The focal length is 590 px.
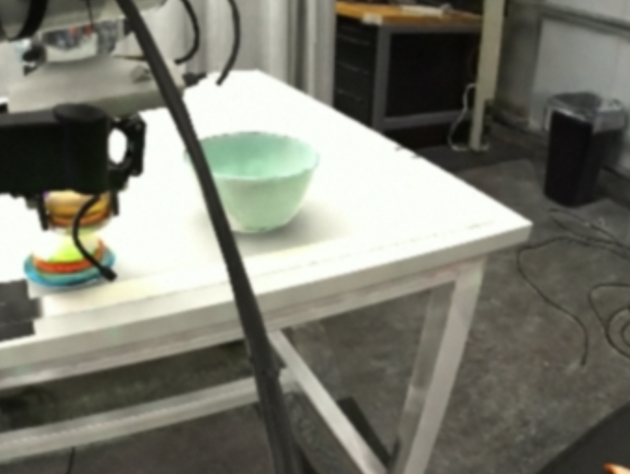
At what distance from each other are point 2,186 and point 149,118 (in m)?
0.865

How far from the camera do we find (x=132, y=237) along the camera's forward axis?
0.657 metres

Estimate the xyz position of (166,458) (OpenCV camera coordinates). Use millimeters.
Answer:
(-345, 536, 1311)

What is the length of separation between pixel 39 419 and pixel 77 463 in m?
0.195

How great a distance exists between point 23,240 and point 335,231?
37.3cm

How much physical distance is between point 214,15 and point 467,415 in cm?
128.9

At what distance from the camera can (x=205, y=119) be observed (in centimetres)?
106.1

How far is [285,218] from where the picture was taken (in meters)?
0.678

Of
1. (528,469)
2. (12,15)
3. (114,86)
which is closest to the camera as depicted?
(12,15)

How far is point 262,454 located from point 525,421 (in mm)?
711

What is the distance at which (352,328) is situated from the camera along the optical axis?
1.831 metres

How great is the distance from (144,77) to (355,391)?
1310mm

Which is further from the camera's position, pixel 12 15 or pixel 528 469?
pixel 528 469

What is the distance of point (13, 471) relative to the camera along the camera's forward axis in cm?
119.8

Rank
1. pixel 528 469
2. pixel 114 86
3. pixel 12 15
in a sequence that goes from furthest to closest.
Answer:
pixel 528 469
pixel 114 86
pixel 12 15

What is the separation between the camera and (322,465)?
1.336 metres

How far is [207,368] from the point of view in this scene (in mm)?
1614

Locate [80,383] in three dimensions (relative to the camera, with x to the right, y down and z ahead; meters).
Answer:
(-0.639, 0.415, 1.501)

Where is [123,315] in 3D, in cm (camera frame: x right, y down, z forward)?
(-17.8, 7.4, 52.5)

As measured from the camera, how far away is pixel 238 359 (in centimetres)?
166.2

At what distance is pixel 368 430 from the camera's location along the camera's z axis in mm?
1448
